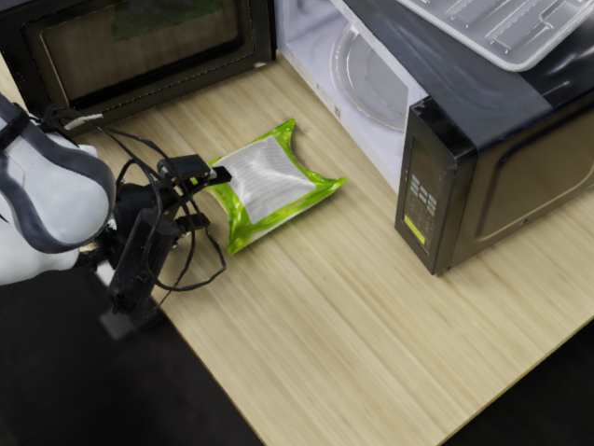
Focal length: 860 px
Going straight from the green noodle packet at <270, 172> to the spot at <19, 390> covers 44.9 inches.
Of the green noodle packet at <270, 172> and the spot at <19, 390>, the one in front from the camera's view is the green noodle packet at <270, 172>.
Depth-wise, of the spot at <200, 269> and the spot at <573, 119>, the nearer is the spot at <573, 119>.
Relative to the camera, the spot at <246, 331> sits at a depth of 40.4 inches.
